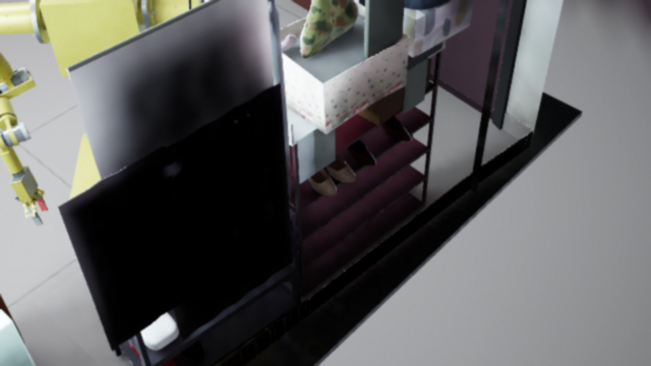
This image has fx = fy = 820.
1. How far is the spot at pixel column 496, row 66 away from the camouflage bag at column 344, row 16?
0.78 m
2. I need the actual distance from the spot at pixel column 36, row 116 to the spot at pixel column 81, row 230, not the on-screen one.
2.13 m
3. what is distance of the camouflage bag at column 344, row 16 to the camera
2.56 m
4. what depth is the spot at pixel column 36, row 116 at
3.98 m
